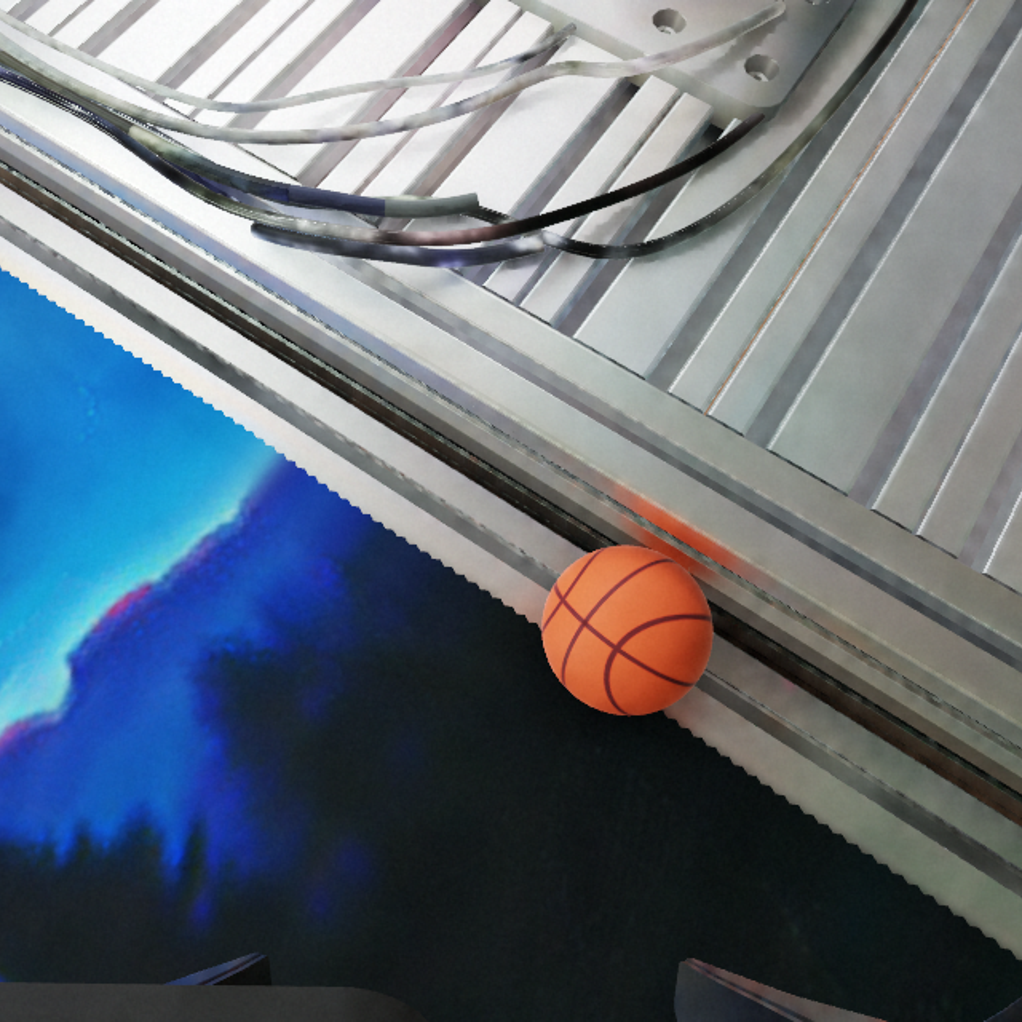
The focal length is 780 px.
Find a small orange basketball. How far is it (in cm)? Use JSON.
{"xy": [639, 649], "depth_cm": 26.4}
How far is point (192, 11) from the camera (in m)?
0.342
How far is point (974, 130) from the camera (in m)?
0.321
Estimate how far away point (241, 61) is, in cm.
33.2
